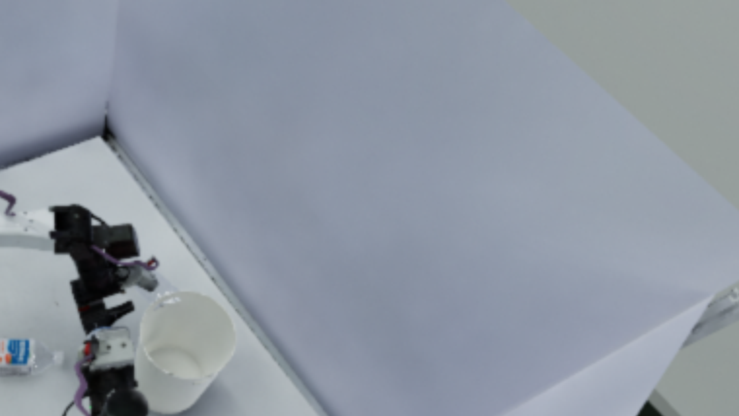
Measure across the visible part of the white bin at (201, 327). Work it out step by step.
Actual size ≈ 18.9 cm
Opposite edges: (142, 319), (213, 380)
Size in pixels = √((213 − 142)² + (380 − 319)²) = 94 px
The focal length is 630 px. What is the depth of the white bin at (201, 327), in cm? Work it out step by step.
Depth = focal length × actual size ÷ size in pixels = 630 × 18.9 ÷ 94 = 126.7 cm
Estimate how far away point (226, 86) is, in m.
1.27
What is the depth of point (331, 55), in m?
1.03
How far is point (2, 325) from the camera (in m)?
1.37
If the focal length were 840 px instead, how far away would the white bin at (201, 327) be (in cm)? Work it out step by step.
Depth = focal length × actual size ÷ size in pixels = 840 × 18.9 ÷ 94 = 168.9 cm
